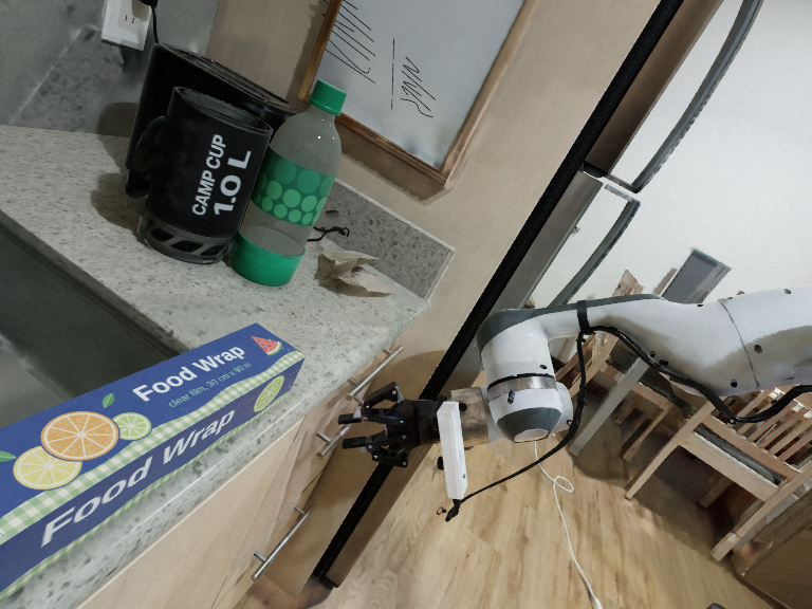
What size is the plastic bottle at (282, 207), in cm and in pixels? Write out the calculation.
Actual span ≈ 22.4 cm
Opposite edges: (252, 282), (323, 110)
Apparent span = √((323 − 252)² + (282 − 110)²) = 186 px
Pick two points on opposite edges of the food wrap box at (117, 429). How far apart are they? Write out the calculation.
Actual span ≈ 7.6 cm
Opposite edges: (90, 391), (159, 487)
Apparent span = √((159 − 90)² + (487 − 391)²) = 118 px
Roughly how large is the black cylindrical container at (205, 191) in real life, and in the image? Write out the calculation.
Actual span ≈ 19.8 cm
Opposite edges: (164, 254), (217, 99)
Apparent span = √((217 − 164)² + (254 − 99)²) = 164 px
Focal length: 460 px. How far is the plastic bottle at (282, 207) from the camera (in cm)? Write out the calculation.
Distance from the camera = focal length × actual span / apparent span = 460 × 22.4 / 186 = 55.4 cm
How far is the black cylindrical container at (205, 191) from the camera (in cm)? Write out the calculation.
Distance from the camera = focal length × actual span / apparent span = 460 × 19.8 / 164 = 55.5 cm
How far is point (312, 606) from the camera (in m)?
1.148
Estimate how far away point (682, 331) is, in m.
0.533
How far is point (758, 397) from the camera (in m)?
1.935
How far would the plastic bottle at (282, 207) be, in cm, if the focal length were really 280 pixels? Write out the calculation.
Distance from the camera = focal length × actual span / apparent span = 280 × 22.4 / 186 = 33.7 cm
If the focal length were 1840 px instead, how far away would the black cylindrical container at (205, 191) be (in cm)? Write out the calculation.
Distance from the camera = focal length × actual span / apparent span = 1840 × 19.8 / 164 = 222.1 cm
